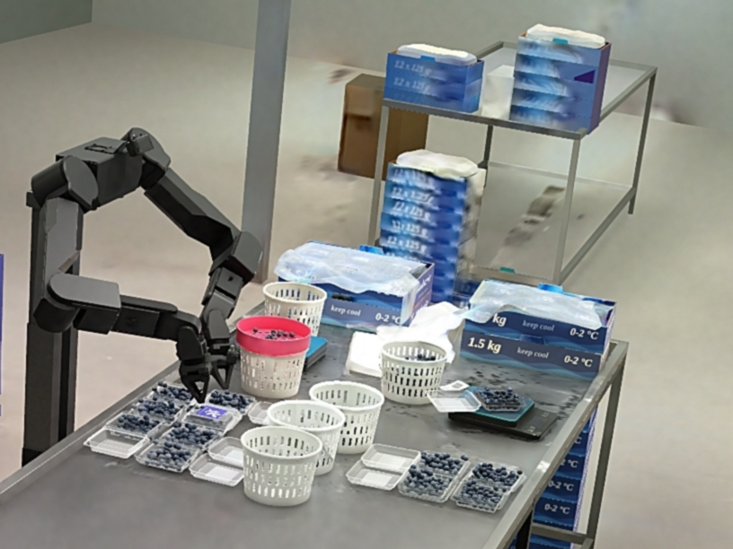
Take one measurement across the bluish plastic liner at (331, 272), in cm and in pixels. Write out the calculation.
Physical span ≈ 40.3 cm
Opposite edges: (279, 258), (415, 296)
Span in pixels = √((415 - 279)² + (296 - 258)²) = 141 px
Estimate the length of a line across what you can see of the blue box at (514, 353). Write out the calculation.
Physical span ≈ 41.1 cm
Opposite edges: (460, 351), (606, 358)
Span in pixels = √((606 - 460)² + (358 - 351)²) = 146 px
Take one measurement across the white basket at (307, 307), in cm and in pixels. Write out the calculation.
Physical span ≈ 16.2 cm
Opposite edges: (265, 298), (321, 312)
Span in pixels = √((321 - 265)² + (312 - 298)²) = 58 px
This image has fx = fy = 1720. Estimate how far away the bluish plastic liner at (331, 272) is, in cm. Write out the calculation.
Distance from the camera = focal length · physical span / span in pixels = 1720 · 40.3 / 141 = 491.6 cm
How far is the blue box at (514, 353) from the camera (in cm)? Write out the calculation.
Distance from the camera = focal length · physical span / span in pixels = 1720 · 41.1 / 146 = 484.2 cm
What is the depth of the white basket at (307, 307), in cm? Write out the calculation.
Distance from the camera = focal length · physical span / span in pixels = 1720 · 16.2 / 58 = 480.4 cm
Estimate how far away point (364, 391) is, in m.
4.164
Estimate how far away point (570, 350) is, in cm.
476.5
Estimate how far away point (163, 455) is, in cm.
387.3
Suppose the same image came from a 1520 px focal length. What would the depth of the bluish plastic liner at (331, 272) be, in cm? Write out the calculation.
Distance from the camera = focal length · physical span / span in pixels = 1520 · 40.3 / 141 = 434.4 cm
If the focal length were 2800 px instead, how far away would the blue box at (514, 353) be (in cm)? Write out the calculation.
Distance from the camera = focal length · physical span / span in pixels = 2800 · 41.1 / 146 = 788.2 cm
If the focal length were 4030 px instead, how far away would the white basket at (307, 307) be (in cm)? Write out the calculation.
Distance from the camera = focal length · physical span / span in pixels = 4030 · 16.2 / 58 = 1125.6 cm
